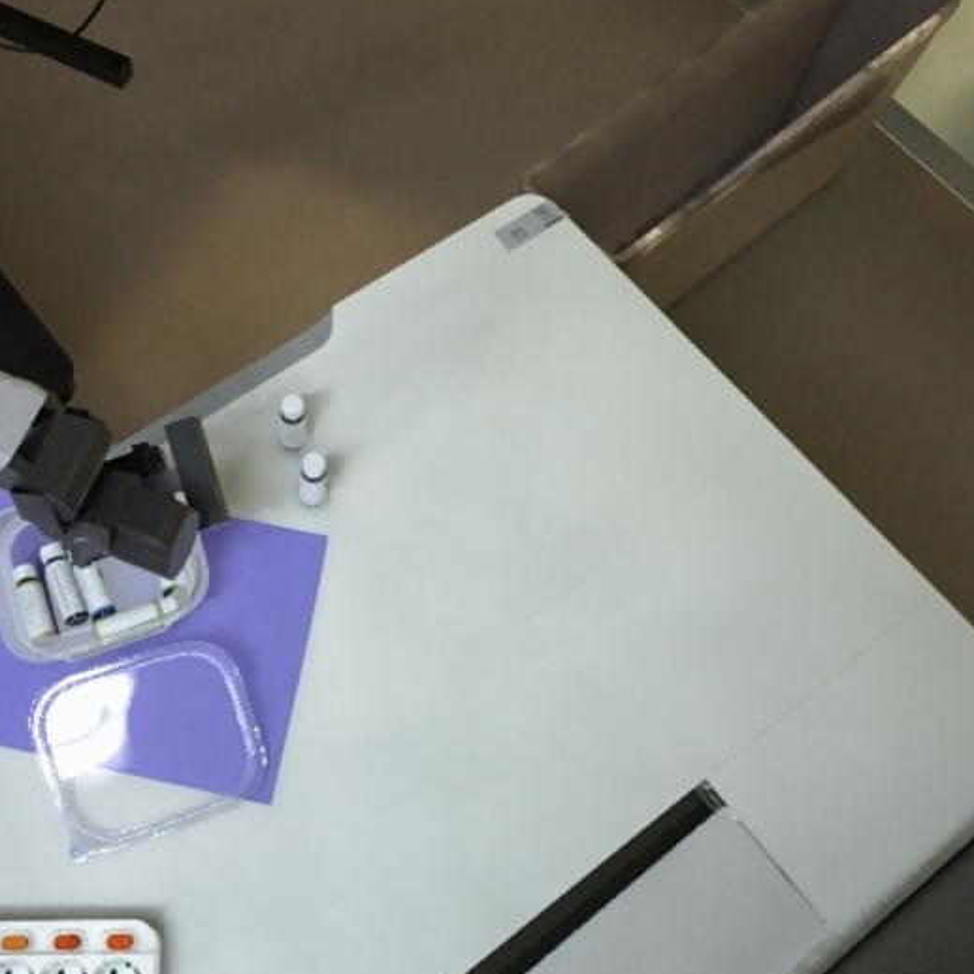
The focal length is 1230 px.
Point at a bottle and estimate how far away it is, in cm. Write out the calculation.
Pixel: (55, 554)
Opposite edges: (48, 544), (79, 625)
Span in pixels = √((79 - 48)² + (625 - 544)²) = 87 px
Actual span ≈ 8.1 cm
Distance = focal length · actual span / span in pixels = 1230 · 8.1 / 87 = 114.5 cm
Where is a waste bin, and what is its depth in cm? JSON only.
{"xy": [779, 119], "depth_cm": 233.4}
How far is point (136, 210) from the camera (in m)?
2.240
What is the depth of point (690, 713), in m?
1.120
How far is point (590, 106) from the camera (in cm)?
237.9
